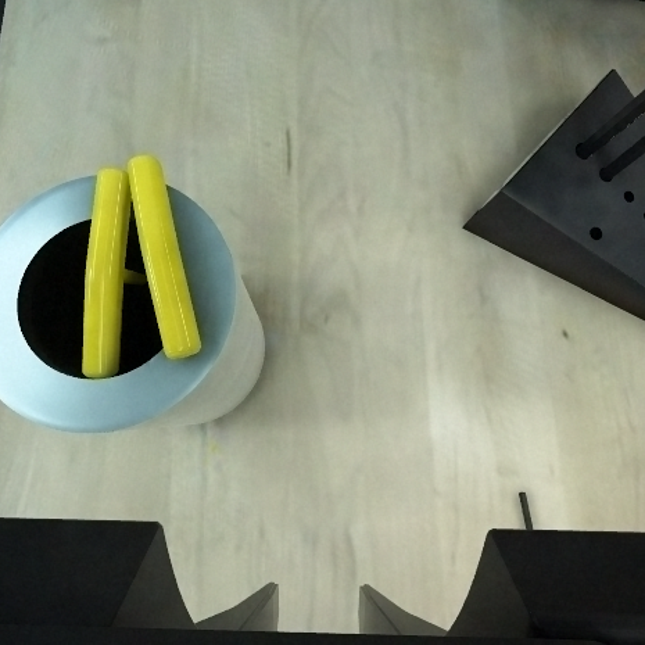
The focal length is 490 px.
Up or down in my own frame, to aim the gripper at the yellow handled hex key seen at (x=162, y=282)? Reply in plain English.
In the gripper's own frame, pointing straight at the yellow handled hex key seen at (x=162, y=282) requires the gripper to move up.
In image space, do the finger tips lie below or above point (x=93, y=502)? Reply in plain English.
In the picture, the finger tips are below point (x=93, y=502).
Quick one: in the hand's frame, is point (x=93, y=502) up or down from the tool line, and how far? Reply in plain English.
The TCP, moving up or down in the tool frame to center on point (x=93, y=502), needs to go 0.098 m down.
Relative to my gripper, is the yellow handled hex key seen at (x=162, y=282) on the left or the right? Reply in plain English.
With the gripper as reference, the yellow handled hex key seen at (x=162, y=282) sits to the left.
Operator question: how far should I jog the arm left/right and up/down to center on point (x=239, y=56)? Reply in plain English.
For the TCP to aim directly at point (x=239, y=56), the required in-plane correction is 0.068 m left and 0.179 m up.
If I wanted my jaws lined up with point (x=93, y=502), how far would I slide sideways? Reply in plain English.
The lateral shift required before the jaws line up with point (x=93, y=502) is 0.143 m left.
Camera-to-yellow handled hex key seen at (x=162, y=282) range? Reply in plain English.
In this image, the depth of the yellow handled hex key seen at (x=162, y=282) is roughly 0.171 m.
